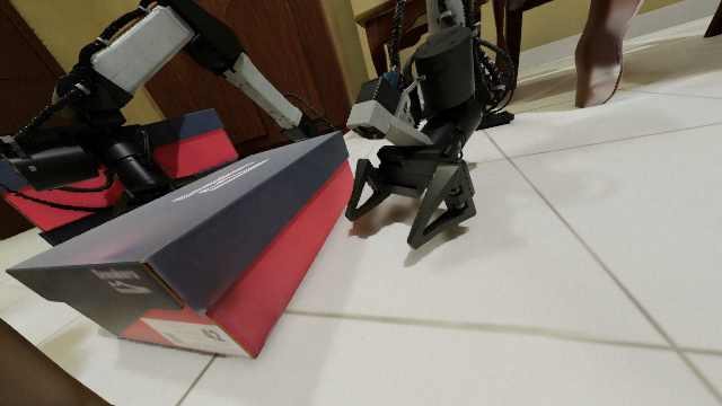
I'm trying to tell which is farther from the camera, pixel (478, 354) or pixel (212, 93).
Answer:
pixel (212, 93)
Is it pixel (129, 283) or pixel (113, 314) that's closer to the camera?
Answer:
pixel (129, 283)
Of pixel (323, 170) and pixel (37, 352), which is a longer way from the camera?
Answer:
pixel (323, 170)
